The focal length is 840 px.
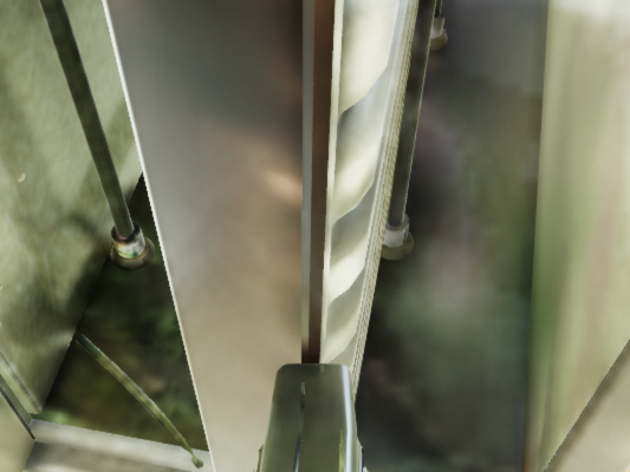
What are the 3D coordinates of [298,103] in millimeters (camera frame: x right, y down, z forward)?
(-2, -14, 87)

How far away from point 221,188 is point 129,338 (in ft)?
0.692

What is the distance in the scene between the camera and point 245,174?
4.02 inches

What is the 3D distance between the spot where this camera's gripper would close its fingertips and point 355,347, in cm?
3.8

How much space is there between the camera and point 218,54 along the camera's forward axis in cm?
8.8

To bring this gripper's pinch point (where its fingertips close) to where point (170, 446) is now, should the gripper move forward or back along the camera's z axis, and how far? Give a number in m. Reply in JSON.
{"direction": "forward", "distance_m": 0.158}

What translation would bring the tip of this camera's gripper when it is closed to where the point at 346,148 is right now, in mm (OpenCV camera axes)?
(4, -39, -21)

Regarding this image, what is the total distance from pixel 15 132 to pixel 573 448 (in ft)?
0.593

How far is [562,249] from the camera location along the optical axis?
0.268 metres

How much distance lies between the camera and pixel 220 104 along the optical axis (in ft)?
0.308

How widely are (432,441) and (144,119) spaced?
0.207 m

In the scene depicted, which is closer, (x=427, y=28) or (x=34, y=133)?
(x=427, y=28)

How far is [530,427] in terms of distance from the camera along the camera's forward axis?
0.273 m

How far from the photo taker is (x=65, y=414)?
0.289m

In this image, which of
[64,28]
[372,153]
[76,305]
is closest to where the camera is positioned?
[372,153]

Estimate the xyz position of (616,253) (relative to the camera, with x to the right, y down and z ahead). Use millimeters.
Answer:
(72, 4, 197)

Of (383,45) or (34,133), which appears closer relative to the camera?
(383,45)

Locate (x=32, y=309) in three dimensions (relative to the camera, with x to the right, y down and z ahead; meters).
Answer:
(-0.090, 0.023, 0.268)

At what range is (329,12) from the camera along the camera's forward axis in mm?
68

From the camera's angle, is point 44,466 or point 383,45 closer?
point 383,45

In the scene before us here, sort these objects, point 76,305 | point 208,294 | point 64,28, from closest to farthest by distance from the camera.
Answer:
1. point 208,294
2. point 64,28
3. point 76,305

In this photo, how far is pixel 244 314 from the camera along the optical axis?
132 mm

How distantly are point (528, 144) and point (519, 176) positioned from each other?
1.9 cm

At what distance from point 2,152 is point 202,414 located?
111 mm

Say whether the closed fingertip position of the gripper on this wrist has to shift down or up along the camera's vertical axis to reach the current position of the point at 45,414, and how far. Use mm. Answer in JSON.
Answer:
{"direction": "down", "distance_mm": 33}

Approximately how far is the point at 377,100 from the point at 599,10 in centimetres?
19.0

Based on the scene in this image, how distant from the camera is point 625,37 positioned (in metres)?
0.225
